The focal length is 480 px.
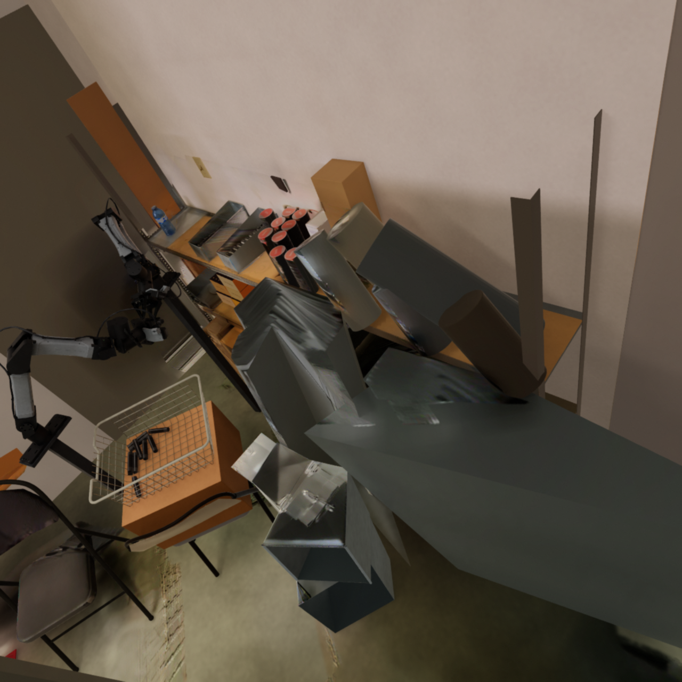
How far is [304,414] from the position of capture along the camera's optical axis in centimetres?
191.1

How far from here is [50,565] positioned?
219.0cm

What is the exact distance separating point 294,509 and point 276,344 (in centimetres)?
56.9

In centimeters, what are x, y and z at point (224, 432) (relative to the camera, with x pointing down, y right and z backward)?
(40.0, -50.9, -208.0)

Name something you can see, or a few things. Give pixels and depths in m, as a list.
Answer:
- white wire basket (201, 395): 1.906 m
- grey folding chair (54, 585): 2.113 m
- grey metal bin (238, 264): 2.075 m
- sheet metal duct (273, 471): 1.747 m
- sheet metal fitting (343, 556): 1.772 m

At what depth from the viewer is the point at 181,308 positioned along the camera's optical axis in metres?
2.307

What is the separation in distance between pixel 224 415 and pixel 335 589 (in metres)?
0.918

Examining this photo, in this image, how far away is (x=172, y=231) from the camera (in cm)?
252.5

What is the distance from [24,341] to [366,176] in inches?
48.00

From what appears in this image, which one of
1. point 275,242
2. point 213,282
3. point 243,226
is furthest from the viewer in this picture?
point 213,282

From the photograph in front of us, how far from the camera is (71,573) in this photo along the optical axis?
212.9cm

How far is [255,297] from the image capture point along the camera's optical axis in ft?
5.844

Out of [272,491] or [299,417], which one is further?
[299,417]

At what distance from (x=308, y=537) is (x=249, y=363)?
59.5 centimetres

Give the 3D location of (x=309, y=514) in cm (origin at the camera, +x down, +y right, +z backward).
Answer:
(57.8, -10.4, -158.6)

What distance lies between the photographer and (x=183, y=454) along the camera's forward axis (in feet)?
6.386

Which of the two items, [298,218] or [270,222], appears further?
[270,222]

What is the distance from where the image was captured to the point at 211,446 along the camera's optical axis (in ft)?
6.105
